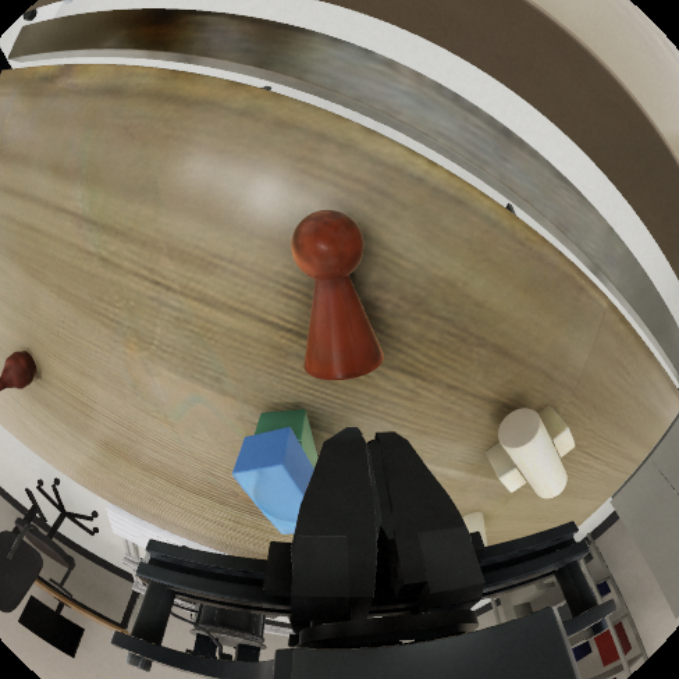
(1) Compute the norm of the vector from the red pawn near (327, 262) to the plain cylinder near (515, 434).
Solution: 14.7 centimeters
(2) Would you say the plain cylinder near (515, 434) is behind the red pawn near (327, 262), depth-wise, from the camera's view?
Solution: yes
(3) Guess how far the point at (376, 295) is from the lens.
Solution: 15.9 centimeters
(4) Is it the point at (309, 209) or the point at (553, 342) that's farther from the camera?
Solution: the point at (553, 342)
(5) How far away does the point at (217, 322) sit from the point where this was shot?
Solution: 16.4 centimeters
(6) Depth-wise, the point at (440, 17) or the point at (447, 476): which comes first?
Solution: the point at (440, 17)
